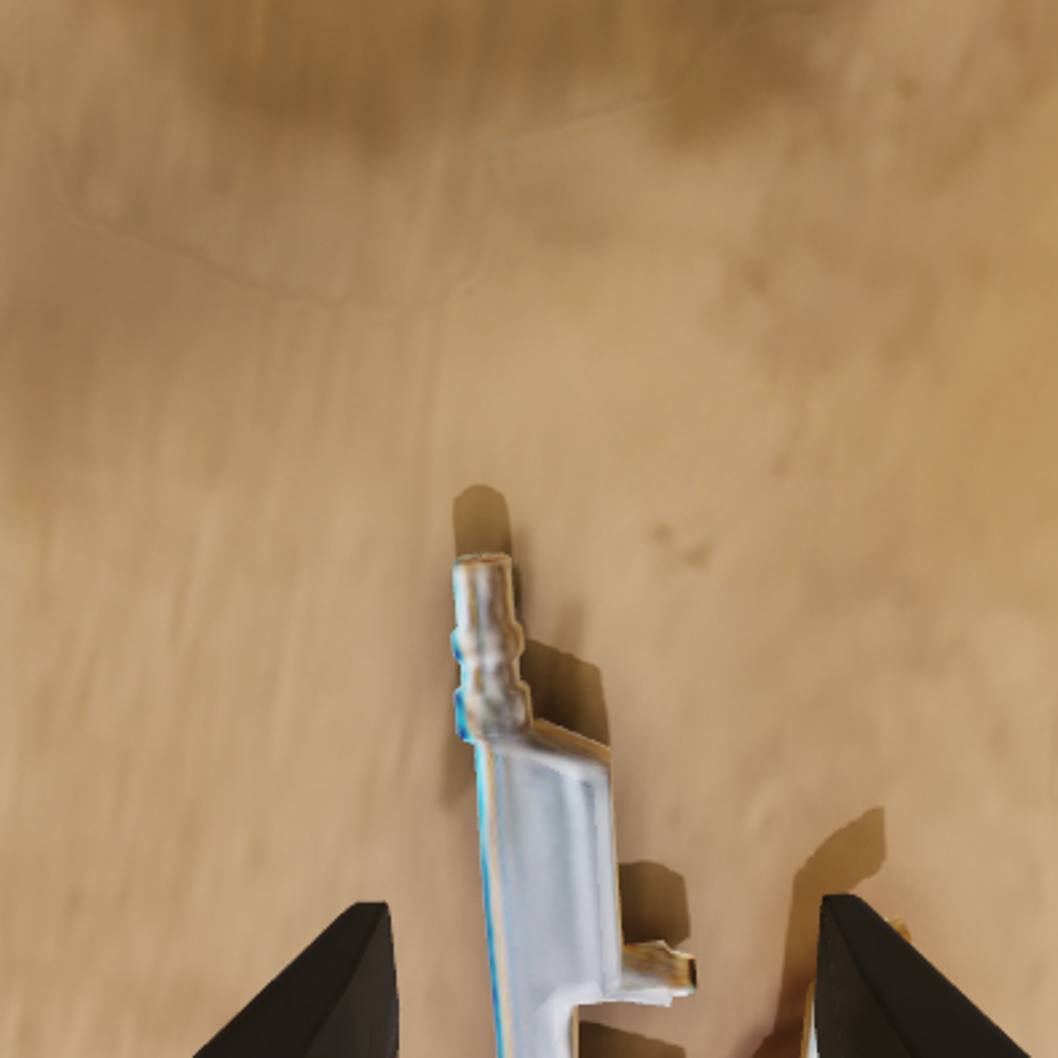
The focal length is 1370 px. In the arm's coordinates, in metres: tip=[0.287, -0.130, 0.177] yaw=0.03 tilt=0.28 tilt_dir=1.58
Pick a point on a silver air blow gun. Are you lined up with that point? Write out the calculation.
Silver air blow gun: at (531, 850)
Where the gripper would land: (602, 663)
Offset right in the image ≈ -0.011 m
Offset up in the image ≈ -0.024 m
Image right, in the arm's axes = (cos(yaw), sin(yaw)) = (cos(0.03), sin(0.03)) = (1.000, 0.030)
Image up, in the arm's axes = (-sin(yaw), cos(yaw)) = (-0.030, 1.000)
Move = offset right × image right + offset up × image up = -0.011 × (1.000, 0.030) + (-0.024) × (-0.030, 1.000) = (-0.010, -0.024) m
New position = tip + move = (0.287, -0.130) + (-0.010, -0.024) = (0.277, -0.154) m
Distance to move = √((-0.010)² + (-0.024)²) = 0.026 m
Lined up (within 0.02 m)? 0.026 ≥ 0.02, so no
